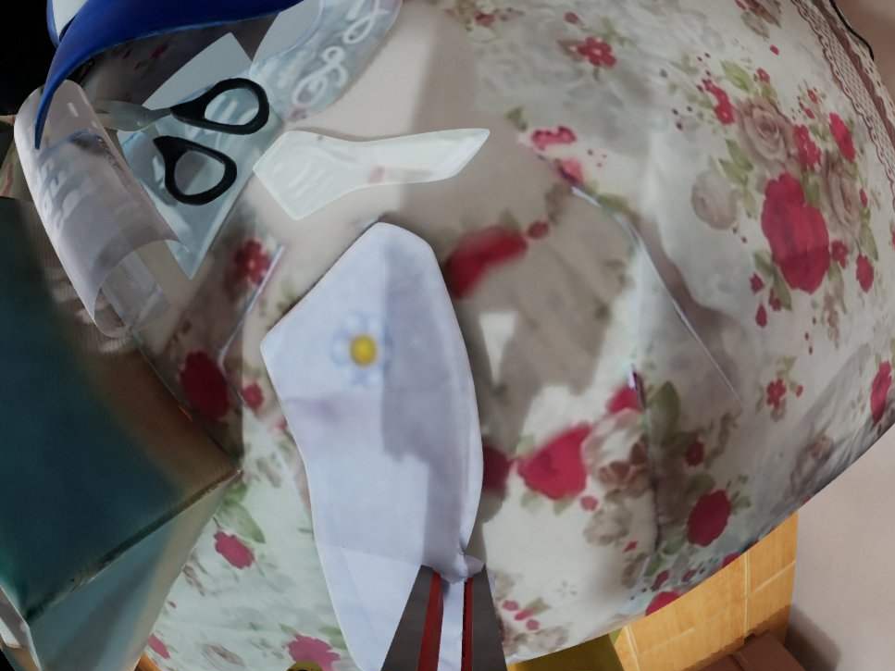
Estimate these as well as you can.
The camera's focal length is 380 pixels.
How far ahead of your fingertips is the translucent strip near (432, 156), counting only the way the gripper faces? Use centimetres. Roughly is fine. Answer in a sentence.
In the gripper's forward direction, the gap from the tips to the translucent strip near (432, 156) measures 3 centimeters.
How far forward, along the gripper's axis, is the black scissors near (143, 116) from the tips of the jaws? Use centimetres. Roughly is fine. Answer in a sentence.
The axial distance from the jaws to the black scissors near (143, 116) is 2 centimeters.
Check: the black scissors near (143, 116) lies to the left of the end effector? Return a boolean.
true
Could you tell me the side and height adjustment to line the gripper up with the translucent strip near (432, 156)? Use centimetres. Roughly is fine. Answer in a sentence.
Pointing the fingers straight at the translucent strip near (432, 156) calls for a shift of 1 centimeter to the left and 17 centimeters up.
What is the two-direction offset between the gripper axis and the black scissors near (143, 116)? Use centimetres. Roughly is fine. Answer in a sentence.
The in-plane displacement from the gripper axis to the black scissors near (143, 116) amounts to 18 centimeters left and 22 centimeters up.
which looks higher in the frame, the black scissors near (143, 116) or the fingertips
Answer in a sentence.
The black scissors near (143, 116) is higher in the frame.
